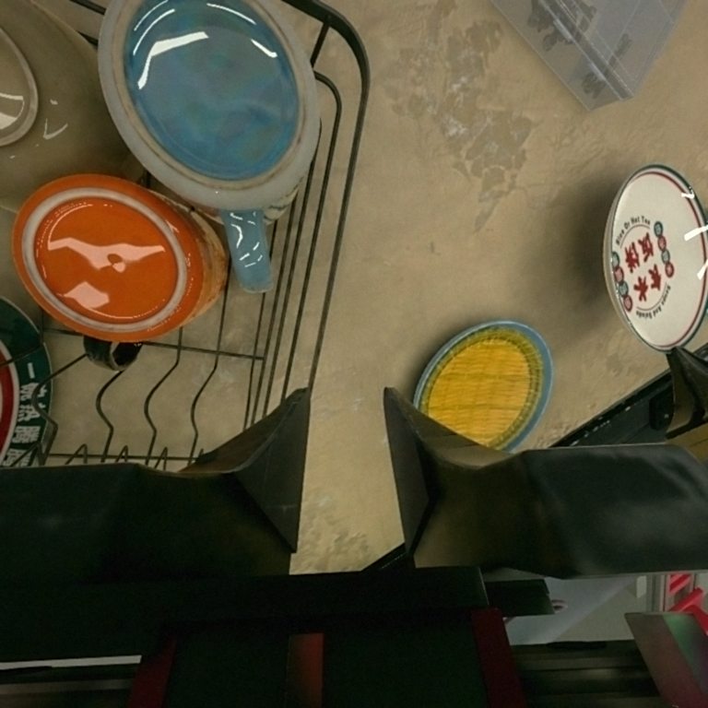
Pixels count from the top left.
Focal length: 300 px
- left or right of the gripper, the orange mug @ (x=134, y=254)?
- left
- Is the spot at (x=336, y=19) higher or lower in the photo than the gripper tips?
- higher
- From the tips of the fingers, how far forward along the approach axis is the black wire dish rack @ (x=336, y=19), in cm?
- around 13.7 centimetres
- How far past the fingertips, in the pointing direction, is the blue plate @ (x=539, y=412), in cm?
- around 10.9 centimetres
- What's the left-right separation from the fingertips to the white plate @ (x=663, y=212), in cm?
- 37.0 centimetres right
